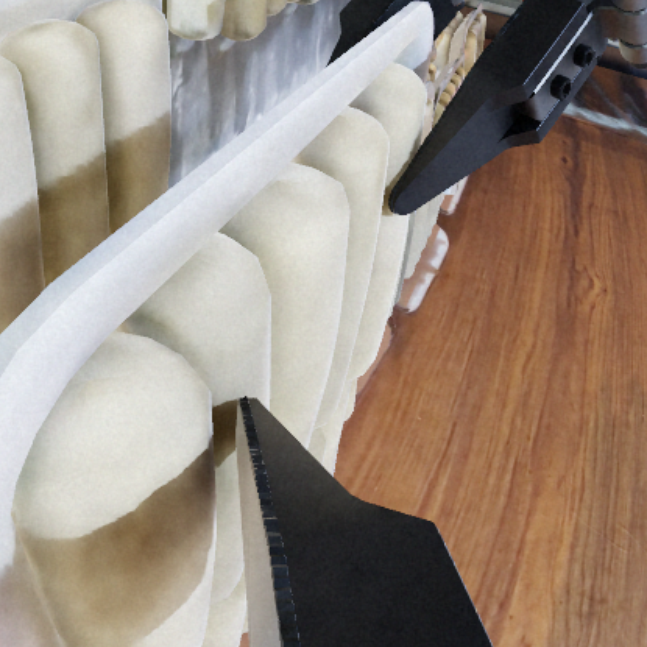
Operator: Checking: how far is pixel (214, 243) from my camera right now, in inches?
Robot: 2.9 in.
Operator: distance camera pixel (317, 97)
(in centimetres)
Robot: 7.8 cm.
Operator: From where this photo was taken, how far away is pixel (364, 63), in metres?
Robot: 0.091 m.
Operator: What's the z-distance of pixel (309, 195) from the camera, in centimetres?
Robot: 9.0 cm.
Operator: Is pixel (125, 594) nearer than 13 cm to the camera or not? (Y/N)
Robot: Y.
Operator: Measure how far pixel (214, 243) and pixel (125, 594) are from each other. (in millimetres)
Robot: 41 mm.
